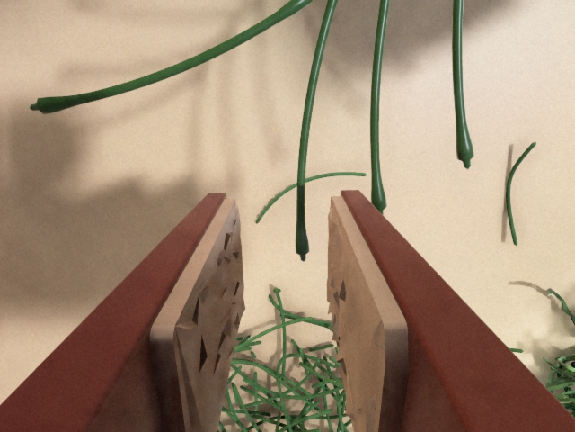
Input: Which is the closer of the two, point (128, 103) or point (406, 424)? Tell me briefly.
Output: Between point (406, 424) and point (128, 103), the nearer to the camera turns out to be point (406, 424).
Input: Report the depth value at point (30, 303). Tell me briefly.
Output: The camera sees point (30, 303) at a depth of 190 millimetres.
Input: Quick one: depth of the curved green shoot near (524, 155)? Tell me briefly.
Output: The camera sees the curved green shoot near (524, 155) at a depth of 158 millimetres.
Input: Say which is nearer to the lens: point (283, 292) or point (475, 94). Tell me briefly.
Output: Between point (283, 292) and point (475, 94), the one more in the foreground is point (475, 94).
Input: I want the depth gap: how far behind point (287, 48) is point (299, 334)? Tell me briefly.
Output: Along the optical axis, point (299, 334) is offset behind point (287, 48) by 48 millimetres.
